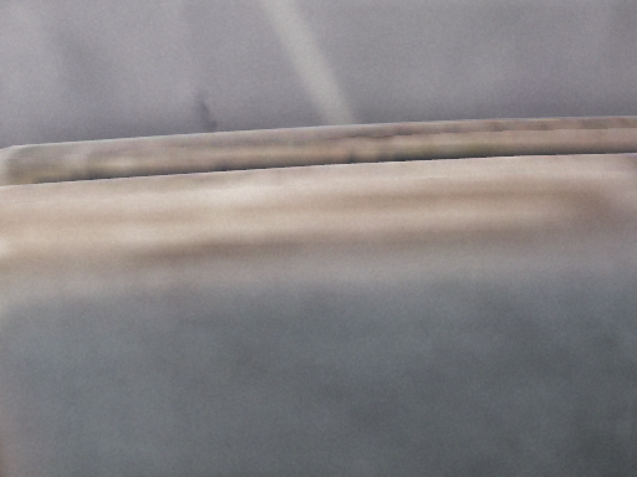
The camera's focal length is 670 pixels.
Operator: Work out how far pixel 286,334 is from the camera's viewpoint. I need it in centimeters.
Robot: About 6.5 cm.
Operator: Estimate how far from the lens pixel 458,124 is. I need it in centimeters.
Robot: 7.4 cm.
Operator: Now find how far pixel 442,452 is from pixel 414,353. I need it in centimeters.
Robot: About 1.3 cm.
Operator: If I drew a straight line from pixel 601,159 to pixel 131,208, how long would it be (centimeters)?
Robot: It comes to 4.2 cm.
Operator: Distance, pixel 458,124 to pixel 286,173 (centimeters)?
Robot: Approximately 2.4 cm.
